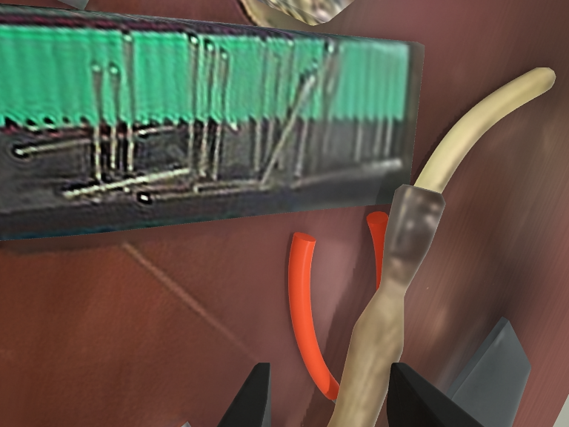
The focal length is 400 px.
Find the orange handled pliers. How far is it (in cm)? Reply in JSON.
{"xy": [298, 279], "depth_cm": 15.8}
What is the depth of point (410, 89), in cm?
15.7
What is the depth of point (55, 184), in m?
0.118
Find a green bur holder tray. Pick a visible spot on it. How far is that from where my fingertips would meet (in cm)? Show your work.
Where the fingertips would meet: pixel (329, 384), depth ≈ 9.0 cm
Green bur holder tray: pixel (199, 118), depth ≈ 12.9 cm
Ahead = object depth - fingertip depth = 12.9 - 9.0 = 3.9 cm
Right of the fingertips ≈ -3.7 cm
Down from the fingertips ≈ -6.9 cm
Total distance = √(ahead² + right² + down²) = √(3.9² + (-3.7)² + (-6.9)²) = 8.7 cm
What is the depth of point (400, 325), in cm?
16.0
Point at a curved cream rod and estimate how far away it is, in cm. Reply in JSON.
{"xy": [464, 137], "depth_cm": 16.9}
